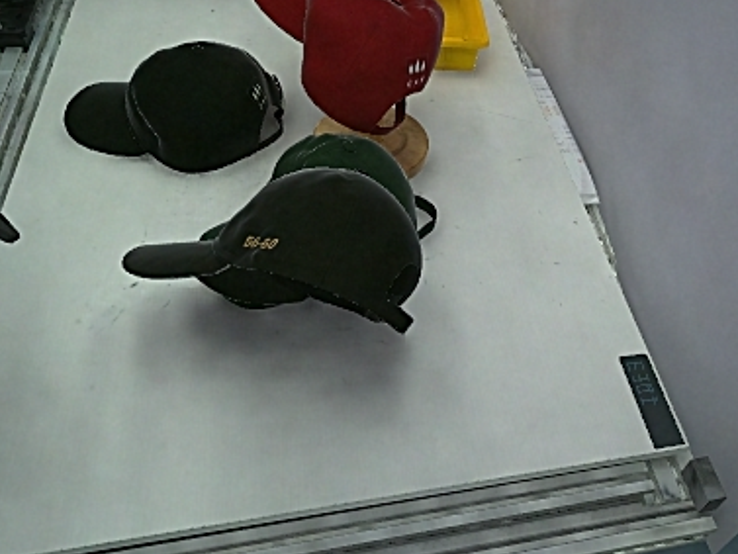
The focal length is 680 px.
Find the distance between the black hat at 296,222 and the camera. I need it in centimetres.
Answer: The camera is 57.0 cm from the black hat at 296,222.
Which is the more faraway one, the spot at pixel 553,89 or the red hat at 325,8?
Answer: The spot at pixel 553,89 is deeper.
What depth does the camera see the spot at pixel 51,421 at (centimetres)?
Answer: About 68.7 cm.
